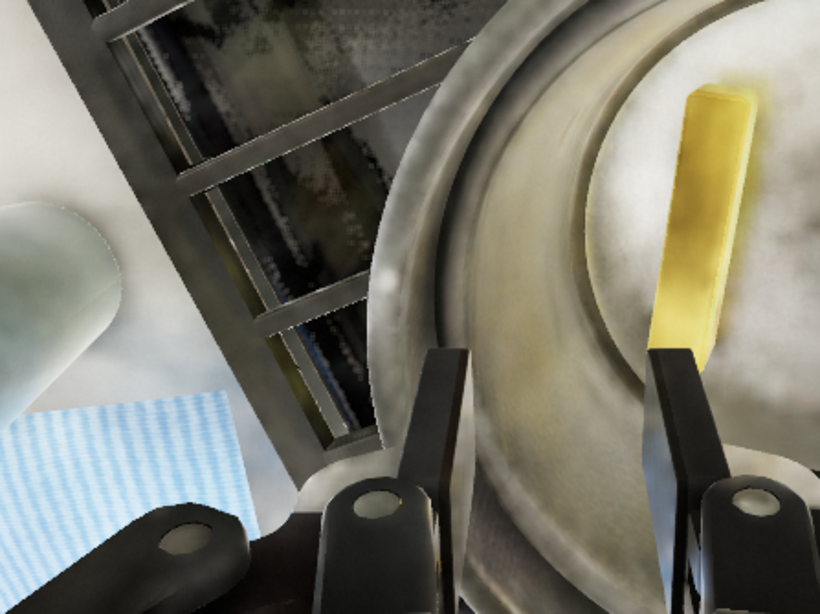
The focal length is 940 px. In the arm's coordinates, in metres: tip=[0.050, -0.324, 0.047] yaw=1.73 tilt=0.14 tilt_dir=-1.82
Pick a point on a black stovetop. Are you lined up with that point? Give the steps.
Black stovetop: at (63, 24)
Spot straight below the gripper: (608, 204)
Error right in the image ≈ -0.164 m
Error up in the image ≈ 0.047 m
Image right, in the arm's axes = (cos(yaw), sin(yaw)) = (cos(1.73), sin(1.73)) = (-0.159, 0.987)
Image up, in the arm's axes = (-sin(yaw), cos(yaw)) = (-0.987, -0.159)
Move = error right × image right + error up × image up = -0.164 × (-0.159, 0.987) + 0.047 × (-0.987, -0.159) = (-0.020, -0.169) m
Goal = tip + move = (0.050, -0.324) + (-0.020, -0.169) = (0.030, -0.493) m
Length of the move = √((-0.020)² + (-0.169)²) = 0.170 m
Lined up (within 0.02 m)? 0.170 ≥ 0.02, so no
